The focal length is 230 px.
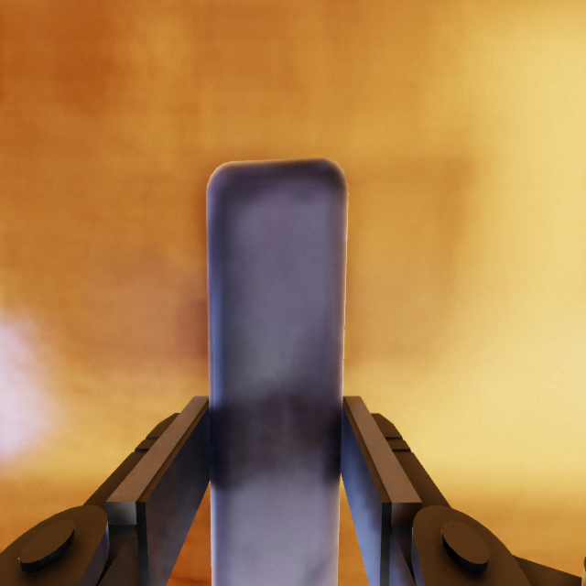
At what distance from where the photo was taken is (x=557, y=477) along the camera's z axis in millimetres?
102

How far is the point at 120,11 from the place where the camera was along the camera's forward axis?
0.09 metres

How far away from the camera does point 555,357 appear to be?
0.320 feet

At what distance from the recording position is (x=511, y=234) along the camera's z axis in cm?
9.4

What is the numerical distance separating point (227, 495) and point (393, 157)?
127mm

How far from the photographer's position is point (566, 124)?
90mm

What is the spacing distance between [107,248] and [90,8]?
9.3 centimetres

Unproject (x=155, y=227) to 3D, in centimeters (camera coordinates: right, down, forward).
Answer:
(-5.8, -2.8, 9.7)

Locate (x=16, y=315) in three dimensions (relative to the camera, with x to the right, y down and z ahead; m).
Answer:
(-0.122, 0.010, 0.101)

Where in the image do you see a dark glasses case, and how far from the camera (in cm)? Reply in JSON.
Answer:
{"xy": [267, 259], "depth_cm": 5.7}

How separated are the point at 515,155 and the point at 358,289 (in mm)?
81

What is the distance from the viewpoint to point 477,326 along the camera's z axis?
0.10 metres

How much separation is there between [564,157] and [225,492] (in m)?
0.17

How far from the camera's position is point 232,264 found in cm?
5.7

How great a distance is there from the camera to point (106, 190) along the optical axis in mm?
96
